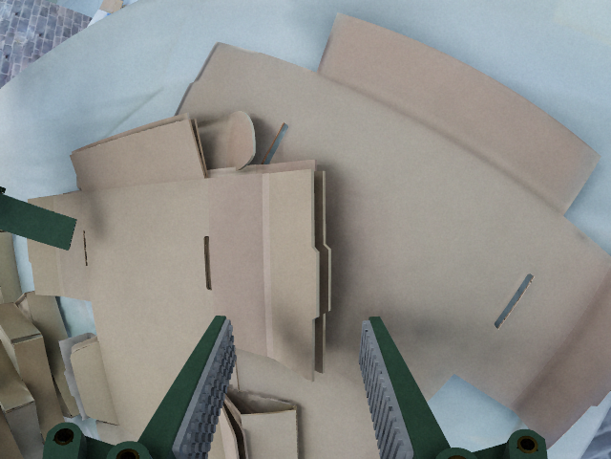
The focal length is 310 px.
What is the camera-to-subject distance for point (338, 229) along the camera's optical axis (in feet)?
0.508

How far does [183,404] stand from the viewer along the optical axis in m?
0.075

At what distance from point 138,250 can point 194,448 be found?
0.160m

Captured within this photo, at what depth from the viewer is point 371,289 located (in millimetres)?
151

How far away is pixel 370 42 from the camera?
0.131 metres

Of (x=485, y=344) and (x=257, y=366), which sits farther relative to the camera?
(x=257, y=366)

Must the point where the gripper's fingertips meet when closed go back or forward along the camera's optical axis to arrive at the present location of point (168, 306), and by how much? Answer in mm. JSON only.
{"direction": "forward", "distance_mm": 59}

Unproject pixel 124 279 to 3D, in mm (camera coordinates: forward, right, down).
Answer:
(205, -134, 37)

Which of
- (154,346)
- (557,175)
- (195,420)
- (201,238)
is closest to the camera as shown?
(195,420)

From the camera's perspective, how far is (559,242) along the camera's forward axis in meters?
0.116

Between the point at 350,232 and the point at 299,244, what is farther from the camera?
the point at 350,232

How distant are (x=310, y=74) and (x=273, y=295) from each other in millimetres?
116

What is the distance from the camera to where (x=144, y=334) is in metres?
0.201

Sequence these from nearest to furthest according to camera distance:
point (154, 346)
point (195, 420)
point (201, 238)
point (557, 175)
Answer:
point (195, 420), point (557, 175), point (201, 238), point (154, 346)

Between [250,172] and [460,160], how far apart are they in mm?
105

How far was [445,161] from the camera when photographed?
0.134 meters

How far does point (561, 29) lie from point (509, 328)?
162 mm

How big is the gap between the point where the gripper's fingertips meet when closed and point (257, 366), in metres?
0.067

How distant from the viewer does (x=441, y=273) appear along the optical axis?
0.454ft

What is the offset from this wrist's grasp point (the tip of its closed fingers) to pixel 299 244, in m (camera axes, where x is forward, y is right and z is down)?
(0.003, 0.001, -0.041)

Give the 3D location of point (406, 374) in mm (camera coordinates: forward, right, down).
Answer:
(89, 32, 46)

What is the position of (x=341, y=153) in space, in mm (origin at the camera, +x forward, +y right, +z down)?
(152, 18, -37)

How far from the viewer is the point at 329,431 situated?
165 millimetres

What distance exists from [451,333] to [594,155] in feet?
0.362

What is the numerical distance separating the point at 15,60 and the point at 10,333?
1570 mm

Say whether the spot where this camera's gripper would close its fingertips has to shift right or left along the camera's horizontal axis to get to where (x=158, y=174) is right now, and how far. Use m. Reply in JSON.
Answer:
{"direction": "left", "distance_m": 0.089}
